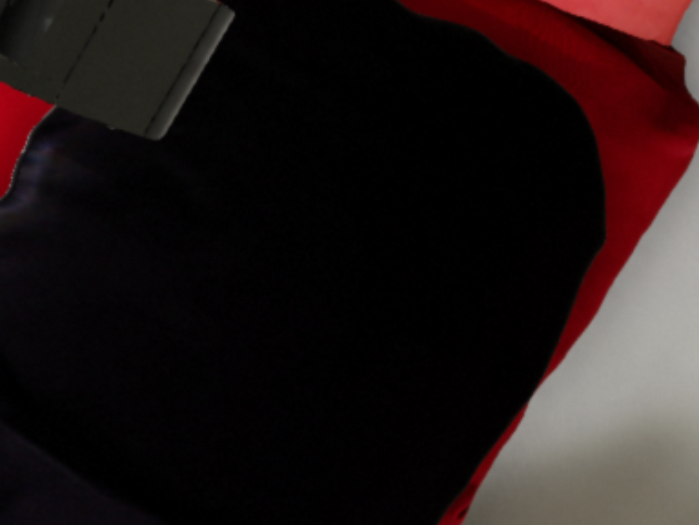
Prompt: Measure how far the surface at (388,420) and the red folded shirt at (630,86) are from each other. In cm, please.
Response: approximately 10 cm

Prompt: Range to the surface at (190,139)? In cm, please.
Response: approximately 68 cm

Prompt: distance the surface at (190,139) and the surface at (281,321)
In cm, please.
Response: approximately 4 cm

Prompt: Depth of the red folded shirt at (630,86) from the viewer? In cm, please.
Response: approximately 72 cm

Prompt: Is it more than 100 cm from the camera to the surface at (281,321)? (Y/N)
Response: N

